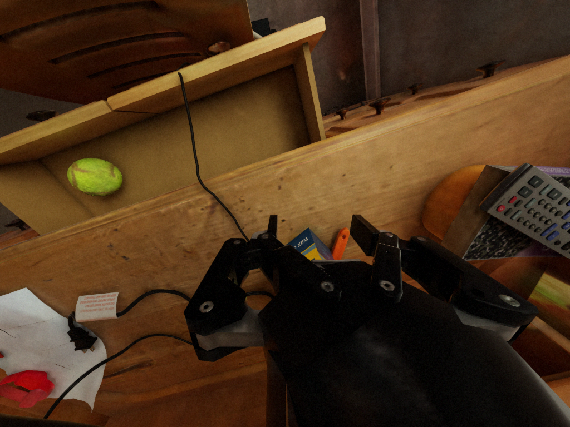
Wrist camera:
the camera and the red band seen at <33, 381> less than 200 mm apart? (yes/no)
No
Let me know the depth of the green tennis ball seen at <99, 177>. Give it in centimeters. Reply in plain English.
The depth of the green tennis ball seen at <99, 177> is 27.5 cm.
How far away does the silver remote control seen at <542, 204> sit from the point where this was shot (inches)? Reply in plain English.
The range from the camera to the silver remote control seen at <542, 204> is 6.6 in.
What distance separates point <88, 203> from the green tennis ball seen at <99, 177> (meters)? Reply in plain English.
The 3D distance between point <88, 203> and the green tennis ball seen at <99, 177> comes to 0.124 m.
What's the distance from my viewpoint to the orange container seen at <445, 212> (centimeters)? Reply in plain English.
The orange container seen at <445, 212> has a depth from the camera of 22.9 cm.
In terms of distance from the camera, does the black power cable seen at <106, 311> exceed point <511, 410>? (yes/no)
Yes
